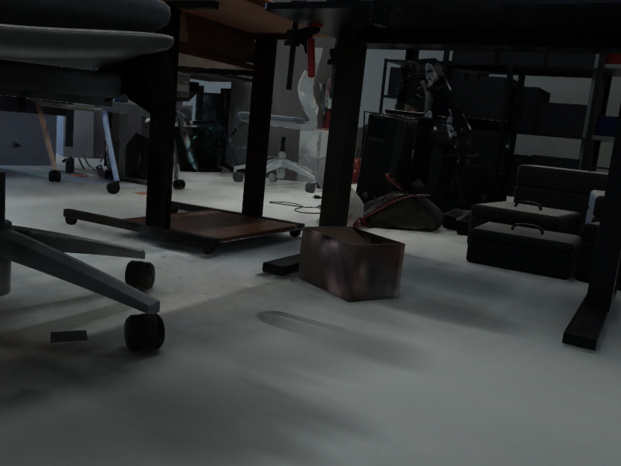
Straight-line distance, the rucksack at (400, 209) to the grey chair at (13, 54)?
1) 2.0 meters
2) 3.3 meters
1)
Compute the depth of the rucksack at (400, 209) in camera coordinates.
1) 5.8 meters
2) 2.7 meters
2)
Which of pixel (507, 205) and the grey chair at (13, 54) is the camera farther from?
1) the grey chair at (13, 54)
2) pixel (507, 205)
2)
Estimate how far from the lens the carton at (350, 278) is.
1) 2.4 meters
2) 1.4 meters
2)
Looking at this photo, what's the depth of the office chair at (303, 90)?
1) 8.1 meters
2) 3.7 meters
3) 1.7 meters
4) 17.6 meters
2)
Pixel (581, 190) — depth?
1) 2.7 meters
2) 1.5 meters
1)
